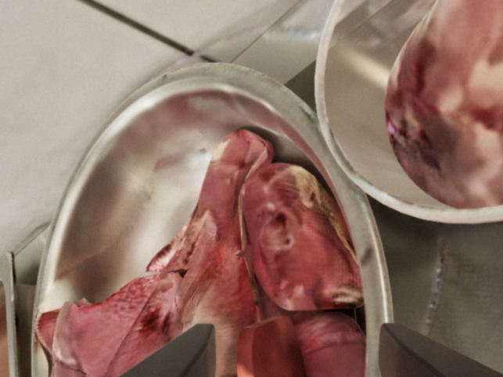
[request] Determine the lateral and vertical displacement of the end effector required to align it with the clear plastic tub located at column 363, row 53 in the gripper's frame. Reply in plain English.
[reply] The gripper should go 4.4 centimetres right and 7.4 centimetres up.
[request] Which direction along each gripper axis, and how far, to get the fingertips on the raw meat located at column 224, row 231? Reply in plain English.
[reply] The hand-frame displacement from the fingertips to the raw meat located at column 224, row 231 is 3.4 centimetres left, 4.1 centimetres down and 23.3 centimetres forward.
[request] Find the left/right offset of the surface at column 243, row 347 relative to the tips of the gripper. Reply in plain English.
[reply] Close to 1.7 centimetres left.
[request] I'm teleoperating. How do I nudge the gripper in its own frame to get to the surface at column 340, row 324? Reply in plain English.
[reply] In the end effector's own frame, reaching the surface at column 340, row 324 takes a move of 4.1 centimetres right, 8.2 centimetres down and 17.3 centimetres forward.
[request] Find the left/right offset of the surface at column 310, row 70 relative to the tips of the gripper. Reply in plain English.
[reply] Close to 2.7 centimetres right.
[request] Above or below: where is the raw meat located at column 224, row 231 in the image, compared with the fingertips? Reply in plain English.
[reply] The raw meat located at column 224, row 231 appears above the fingertips in the image.
